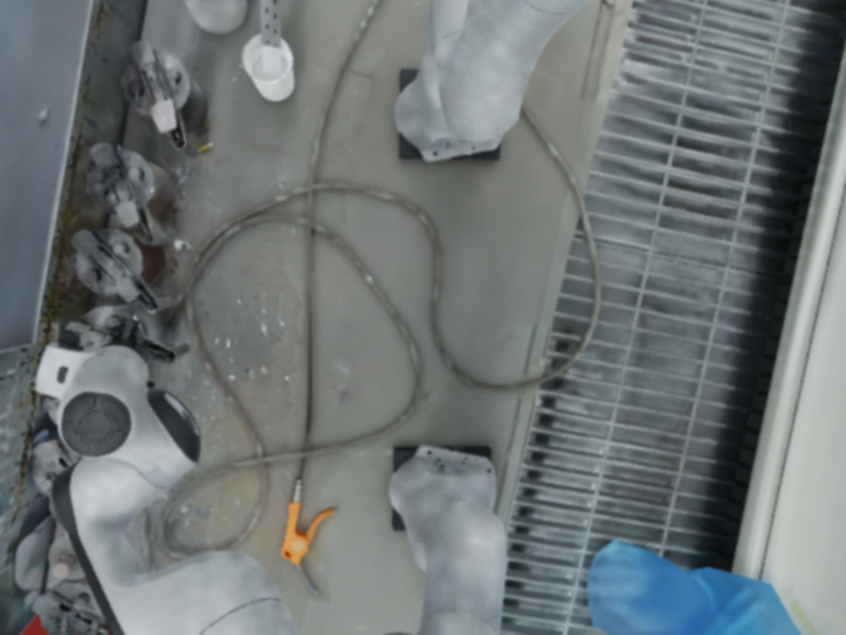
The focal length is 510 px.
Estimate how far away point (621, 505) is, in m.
1.15
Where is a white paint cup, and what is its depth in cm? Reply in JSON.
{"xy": [272, 93], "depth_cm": 95.5}
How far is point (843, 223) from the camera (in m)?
0.79
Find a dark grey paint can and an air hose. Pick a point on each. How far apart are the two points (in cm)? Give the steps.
Dark grey paint can: pixel (169, 84), depth ~ 87.0 cm
Air hose: pixel (190, 279), depth ~ 100.3 cm
Gap in the image plane ~ 33.4 cm
Depth gap = 100.3 - 87.0 = 13.3 cm
Distance = sqrt(gap in the image plane**2 + depth gap**2) = sqrt(33.4**2 + 13.3**2) = 36.0 cm
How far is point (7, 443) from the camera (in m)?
0.82
